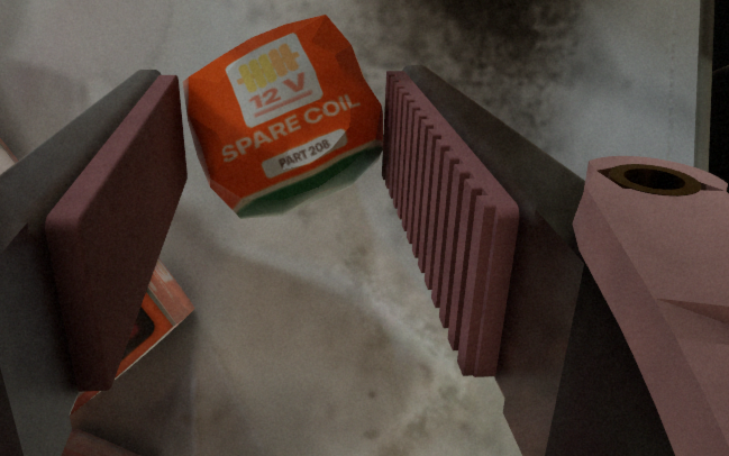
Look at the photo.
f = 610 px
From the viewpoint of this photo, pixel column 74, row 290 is 2.1 inches away.
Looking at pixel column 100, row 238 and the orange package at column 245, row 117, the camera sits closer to pixel column 100, row 238.
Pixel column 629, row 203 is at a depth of 1.7 inches.
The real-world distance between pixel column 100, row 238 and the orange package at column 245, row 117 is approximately 1.7 inches.
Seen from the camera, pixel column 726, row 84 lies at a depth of 21.1 inches.
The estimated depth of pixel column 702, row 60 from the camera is 10.7 inches.
